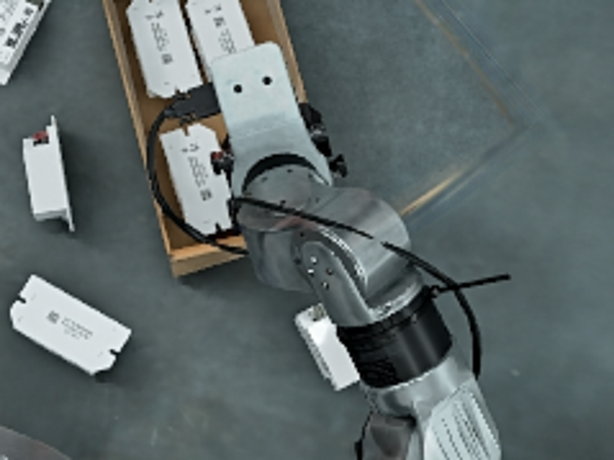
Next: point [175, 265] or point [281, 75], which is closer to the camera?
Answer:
point [281, 75]
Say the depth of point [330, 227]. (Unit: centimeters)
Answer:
90.8 cm
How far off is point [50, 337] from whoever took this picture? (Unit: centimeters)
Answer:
116.0 cm
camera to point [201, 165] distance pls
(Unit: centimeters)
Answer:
119.0 cm
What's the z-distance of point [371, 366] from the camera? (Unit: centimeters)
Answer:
93.5 cm
